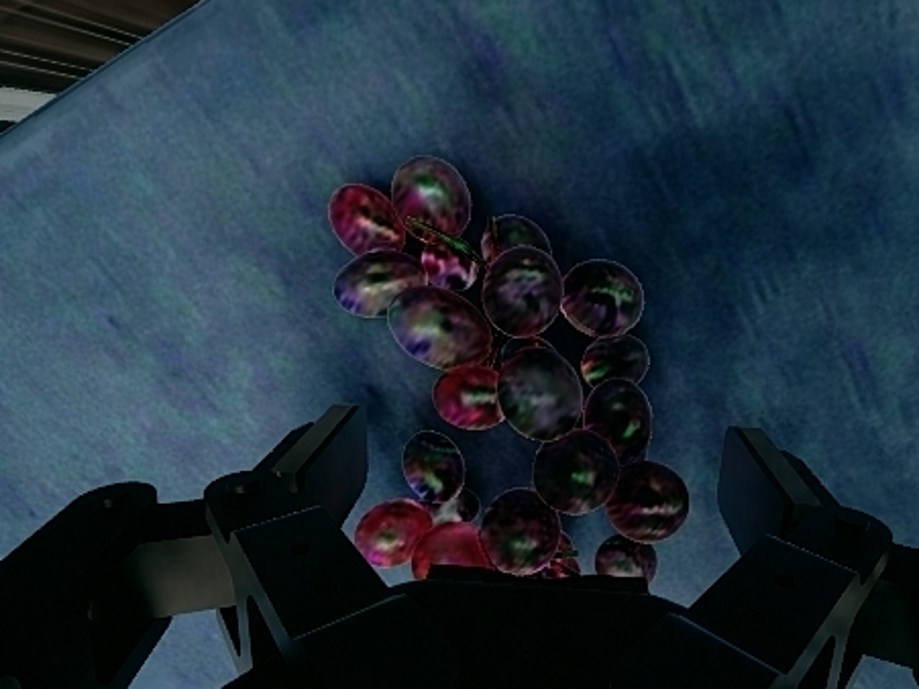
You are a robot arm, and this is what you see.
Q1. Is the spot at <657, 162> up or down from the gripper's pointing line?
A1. Go up.

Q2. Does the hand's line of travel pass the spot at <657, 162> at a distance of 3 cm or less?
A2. No

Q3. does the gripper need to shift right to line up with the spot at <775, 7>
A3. Yes

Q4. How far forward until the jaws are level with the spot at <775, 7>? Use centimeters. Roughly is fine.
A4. Estimated 1 cm.

